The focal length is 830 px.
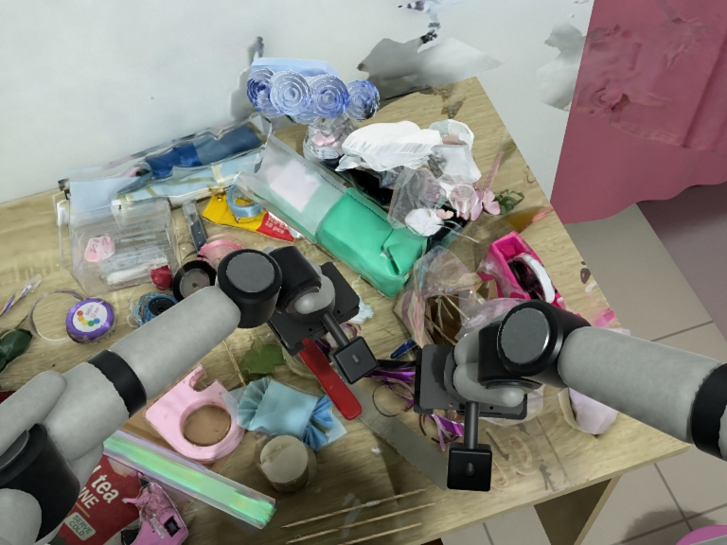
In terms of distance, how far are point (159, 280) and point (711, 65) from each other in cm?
116.7

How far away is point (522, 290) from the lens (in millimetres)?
1134

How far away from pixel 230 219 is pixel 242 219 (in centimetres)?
1.9

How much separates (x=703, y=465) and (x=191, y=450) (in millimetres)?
1224

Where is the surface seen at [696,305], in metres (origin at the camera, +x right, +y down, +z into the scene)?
(0.809, 0.079, 2.028)

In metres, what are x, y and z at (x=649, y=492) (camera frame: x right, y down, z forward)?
(0.611, 0.470, 1.780)

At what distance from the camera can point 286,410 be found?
108.0 cm

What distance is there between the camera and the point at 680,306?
2.028 metres

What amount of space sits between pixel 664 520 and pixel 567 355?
4.226 feet

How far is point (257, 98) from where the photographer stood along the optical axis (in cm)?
113.1

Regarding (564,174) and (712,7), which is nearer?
(712,7)

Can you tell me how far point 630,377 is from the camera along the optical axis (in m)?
0.592

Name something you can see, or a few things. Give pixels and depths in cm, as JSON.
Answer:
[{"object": "grey ruler", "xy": [368, 416], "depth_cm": 110.7}, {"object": "green white wrapped roll", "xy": [328, 219], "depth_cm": 118.8}, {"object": "pink glue gun", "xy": [159, 523], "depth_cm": 101.7}, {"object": "purple ribbon roll", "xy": [95, 324], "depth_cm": 119.1}, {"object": "clear bag", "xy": [454, 277], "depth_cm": 108.9}, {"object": "red utility knife", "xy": [346, 399], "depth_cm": 110.3}]

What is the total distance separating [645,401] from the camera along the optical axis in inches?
22.91

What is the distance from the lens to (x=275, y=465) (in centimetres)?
101.8

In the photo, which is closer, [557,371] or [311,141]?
[557,371]

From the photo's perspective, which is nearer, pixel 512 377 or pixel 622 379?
pixel 622 379

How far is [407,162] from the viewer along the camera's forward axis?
3.225 ft
